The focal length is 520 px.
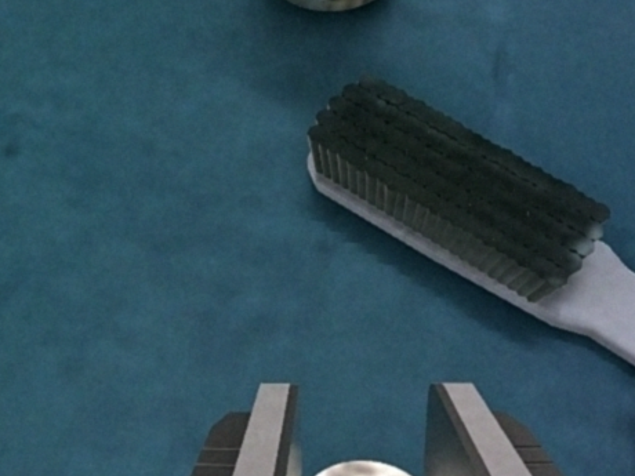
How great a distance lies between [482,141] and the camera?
16.8 centimetres

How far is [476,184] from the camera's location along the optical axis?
16.2 centimetres

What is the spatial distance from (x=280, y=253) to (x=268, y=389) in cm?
10.1

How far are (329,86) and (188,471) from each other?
0.488 ft

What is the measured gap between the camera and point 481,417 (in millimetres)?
76

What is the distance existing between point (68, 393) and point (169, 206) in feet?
0.24

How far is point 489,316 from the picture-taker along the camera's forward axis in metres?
0.17

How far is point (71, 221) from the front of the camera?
19.2 cm

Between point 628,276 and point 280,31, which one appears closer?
point 628,276

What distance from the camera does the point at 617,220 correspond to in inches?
7.32

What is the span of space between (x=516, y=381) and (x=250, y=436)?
0.12m

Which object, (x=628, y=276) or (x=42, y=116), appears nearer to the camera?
(x=628, y=276)

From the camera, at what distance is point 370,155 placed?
0.552ft

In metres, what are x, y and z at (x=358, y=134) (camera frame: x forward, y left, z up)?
(0.170, -0.013, 0.032)

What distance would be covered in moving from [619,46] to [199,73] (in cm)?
16.7

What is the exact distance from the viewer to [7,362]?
17.2cm

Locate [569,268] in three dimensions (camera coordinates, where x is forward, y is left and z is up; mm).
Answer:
(150, -73, -9)

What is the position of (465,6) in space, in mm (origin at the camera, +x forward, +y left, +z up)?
(225, -61, 94)

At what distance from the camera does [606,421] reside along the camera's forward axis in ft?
0.52

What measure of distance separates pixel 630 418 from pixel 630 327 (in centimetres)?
2.9

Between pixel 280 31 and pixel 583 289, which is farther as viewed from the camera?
pixel 280 31
